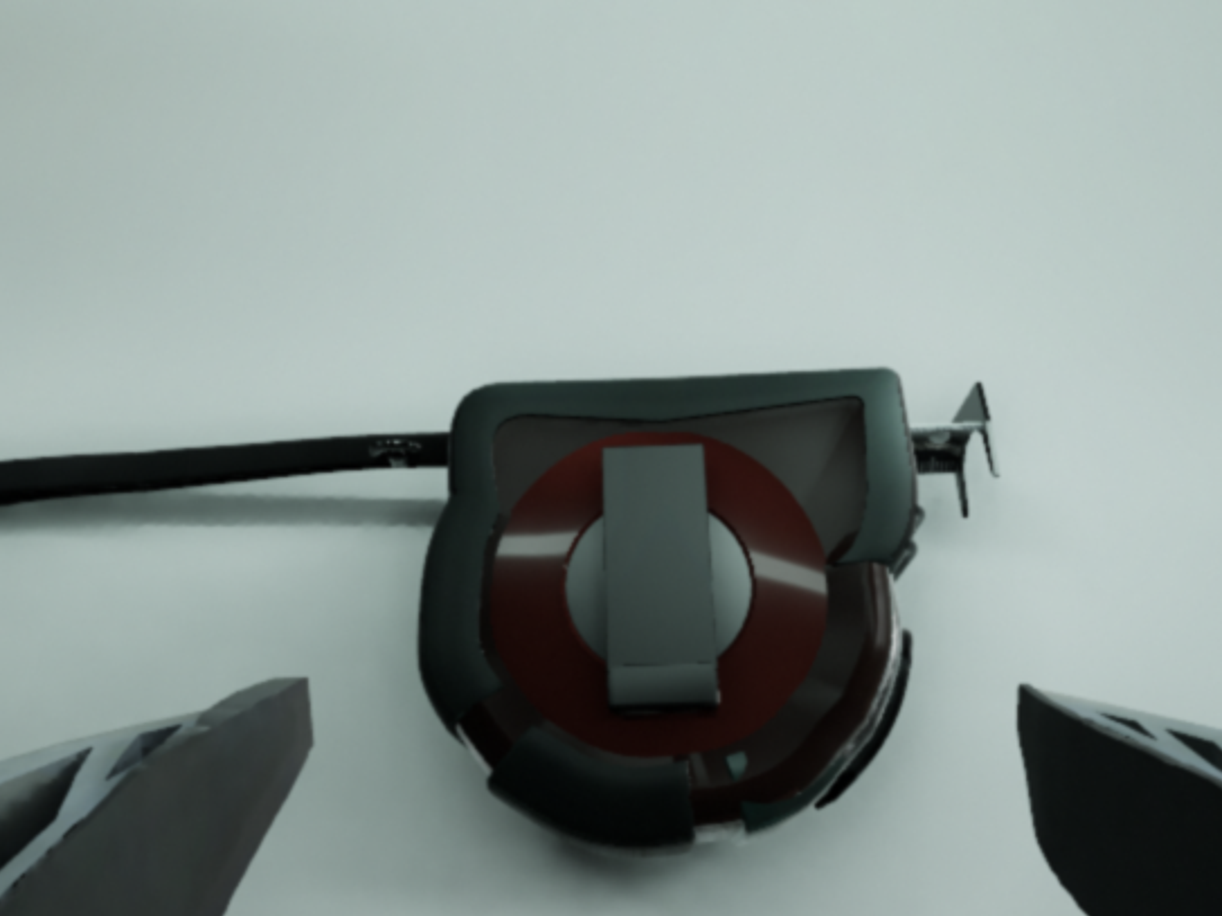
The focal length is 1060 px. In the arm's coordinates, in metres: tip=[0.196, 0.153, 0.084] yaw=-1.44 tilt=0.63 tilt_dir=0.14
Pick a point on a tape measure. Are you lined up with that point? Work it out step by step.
Tape measure: pixel (653, 710)
Spot straight below the gripper: (654, 813)
Gap right in the picture ~ 0.000 m
Gap up in the picture ~ 0.015 m
Picture right, in the arm's axes = (cos(yaw), sin(yaw)) = (cos(-1.44), sin(-1.44)) = (0.130, -0.991)
Picture up, in the arm's axes = (-sin(yaw), cos(yaw)) = (0.991, 0.130)
Move = gap right * picture right + gap up * picture up = 0.000 * (0.130, -0.991) + 0.015 * (0.991, 0.130) = (0.015, 0.002) m
Goal = tip + move = (0.196, 0.153) + (0.015, 0.002) = (0.211, 0.155) m
Length of the move = sqrt(0.015**2 + 0.002**2) = 0.015 m
Lined up (within 0.02 m)? 0.015 < 0.02, so yes
